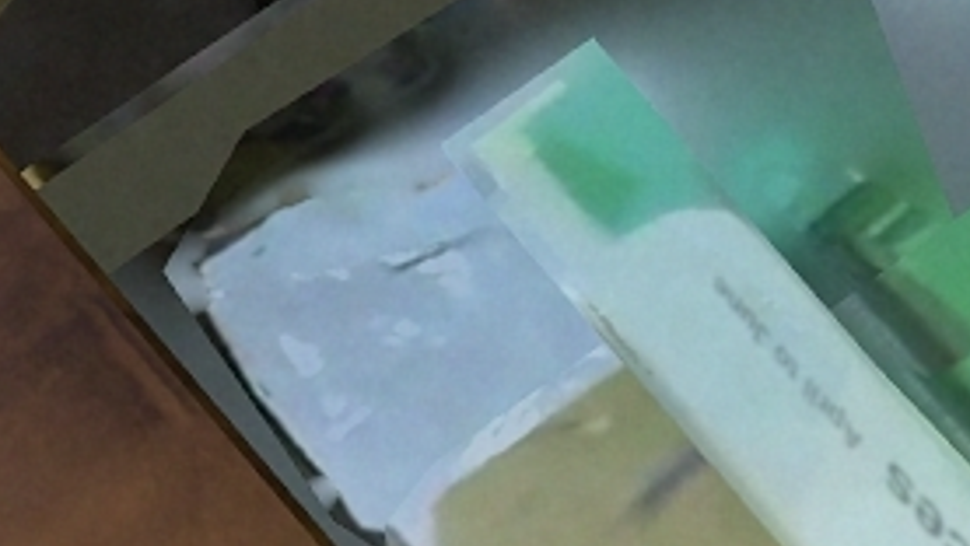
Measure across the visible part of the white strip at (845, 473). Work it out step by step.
Real span ≈ 5.2 cm
Endpoints: (770, 538), (916, 413)
Span in pixels = √((916 − 770)² + (538 − 413)²) = 192 px
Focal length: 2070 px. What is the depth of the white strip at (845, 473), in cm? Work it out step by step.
Distance from the camera = focal length × real span ÷ span in pixels = 2070 × 5.2 ÷ 192 = 56.1 cm
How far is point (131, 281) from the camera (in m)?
0.620
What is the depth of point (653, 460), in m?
0.580
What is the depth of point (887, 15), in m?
0.647
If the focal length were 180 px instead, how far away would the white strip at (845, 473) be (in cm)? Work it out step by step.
Distance from the camera = focal length × real span ÷ span in pixels = 180 × 5.2 ÷ 192 = 4.9 cm
